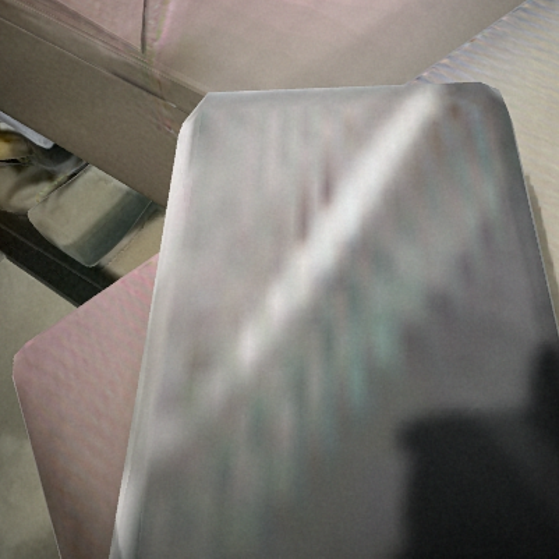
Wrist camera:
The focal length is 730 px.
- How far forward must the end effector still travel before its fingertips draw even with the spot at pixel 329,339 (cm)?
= 2.9
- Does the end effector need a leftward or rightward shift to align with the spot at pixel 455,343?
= right
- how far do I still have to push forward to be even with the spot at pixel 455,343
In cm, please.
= 2.7
